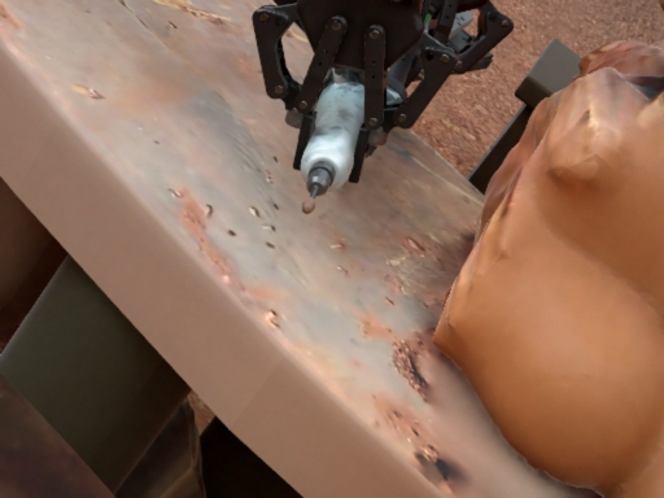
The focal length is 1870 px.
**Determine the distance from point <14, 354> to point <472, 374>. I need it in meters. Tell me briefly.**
roughly 0.30 m

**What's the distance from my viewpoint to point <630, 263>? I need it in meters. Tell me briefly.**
Somewhere near 1.18 m.

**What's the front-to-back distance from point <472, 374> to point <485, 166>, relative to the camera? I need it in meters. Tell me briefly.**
Roughly 0.99 m.

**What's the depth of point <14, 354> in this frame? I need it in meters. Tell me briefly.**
Around 1.23 m.

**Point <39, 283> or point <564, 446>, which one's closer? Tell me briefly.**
Looks like point <564, 446>.

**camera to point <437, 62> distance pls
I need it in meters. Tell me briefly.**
Looks like 1.21 m.

